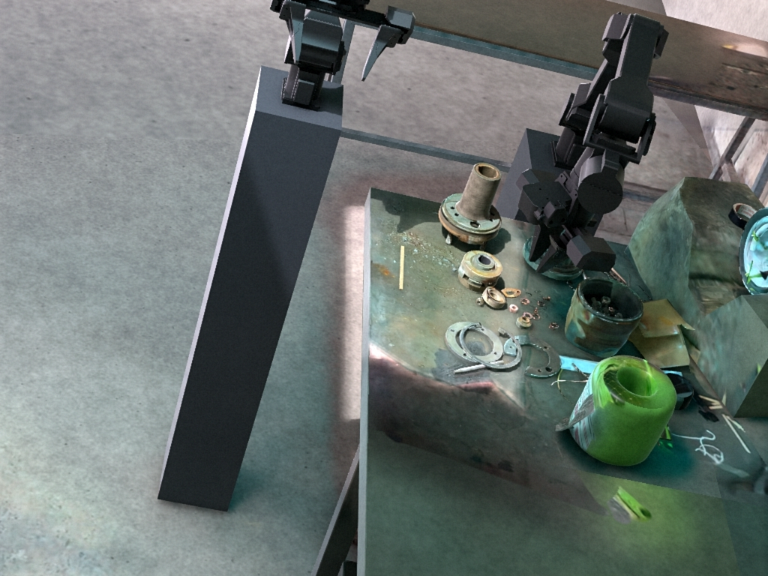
the flanged cylindrical sleeve located at (x=470, y=226) depth - 2.1 metres.
